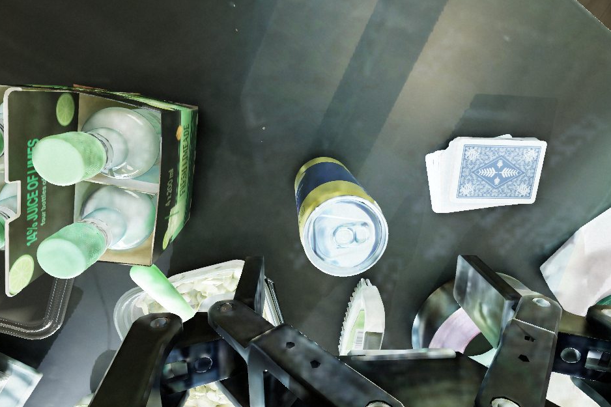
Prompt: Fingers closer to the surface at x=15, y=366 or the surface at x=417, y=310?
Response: The surface at x=417, y=310.

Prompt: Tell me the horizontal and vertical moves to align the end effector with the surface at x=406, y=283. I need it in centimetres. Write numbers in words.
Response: Right by nine centimetres, down by thirteen centimetres.

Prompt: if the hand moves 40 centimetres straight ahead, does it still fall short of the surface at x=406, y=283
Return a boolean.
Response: False

